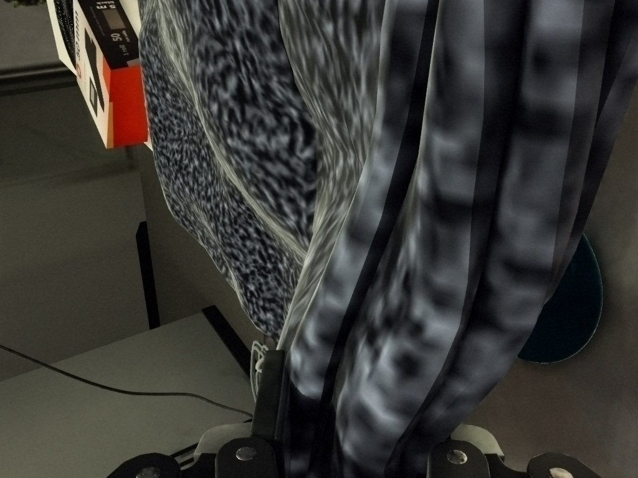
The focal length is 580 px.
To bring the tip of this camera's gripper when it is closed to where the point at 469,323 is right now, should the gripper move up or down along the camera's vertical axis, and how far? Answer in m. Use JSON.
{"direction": "up", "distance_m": 0.026}

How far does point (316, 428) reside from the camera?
0.480 ft

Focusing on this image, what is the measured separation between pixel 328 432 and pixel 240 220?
0.370 metres

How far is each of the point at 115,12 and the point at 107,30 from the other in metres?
0.042

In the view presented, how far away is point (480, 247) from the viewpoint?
9.3 cm

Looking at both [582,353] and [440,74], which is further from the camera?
[582,353]

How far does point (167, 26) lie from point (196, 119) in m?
0.142

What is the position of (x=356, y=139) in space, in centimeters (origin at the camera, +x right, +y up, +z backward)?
(1.1, 3.0, -17.5)

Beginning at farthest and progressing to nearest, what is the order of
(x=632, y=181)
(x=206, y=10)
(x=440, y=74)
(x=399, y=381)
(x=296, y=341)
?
(x=206, y=10) > (x=632, y=181) > (x=296, y=341) > (x=399, y=381) > (x=440, y=74)

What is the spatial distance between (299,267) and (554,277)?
34.8cm

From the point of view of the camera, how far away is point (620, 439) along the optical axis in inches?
11.21

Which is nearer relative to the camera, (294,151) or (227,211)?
(294,151)

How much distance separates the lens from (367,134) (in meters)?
0.151

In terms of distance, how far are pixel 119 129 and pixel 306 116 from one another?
26.91 inches

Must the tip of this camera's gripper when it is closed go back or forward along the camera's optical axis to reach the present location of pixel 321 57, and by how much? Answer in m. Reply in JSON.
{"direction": "forward", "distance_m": 0.027}

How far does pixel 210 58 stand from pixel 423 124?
0.232 meters

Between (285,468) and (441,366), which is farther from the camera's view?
(285,468)

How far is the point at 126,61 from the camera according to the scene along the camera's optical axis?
2.549 ft

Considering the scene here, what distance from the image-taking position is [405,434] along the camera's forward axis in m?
0.116

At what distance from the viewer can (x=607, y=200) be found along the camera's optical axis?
0.256 m

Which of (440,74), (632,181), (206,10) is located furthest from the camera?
(206,10)

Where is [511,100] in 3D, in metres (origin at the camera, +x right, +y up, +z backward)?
(0.028, 0.020, -0.083)

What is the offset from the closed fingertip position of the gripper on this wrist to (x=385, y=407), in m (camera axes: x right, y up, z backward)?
(0.007, 0.009, 0.052)

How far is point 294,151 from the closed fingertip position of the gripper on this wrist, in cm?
13.6

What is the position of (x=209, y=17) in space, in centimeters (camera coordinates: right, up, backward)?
(-5.4, 10.9, -28.4)

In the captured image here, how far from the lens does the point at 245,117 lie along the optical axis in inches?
11.51

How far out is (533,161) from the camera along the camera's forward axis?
0.084 m
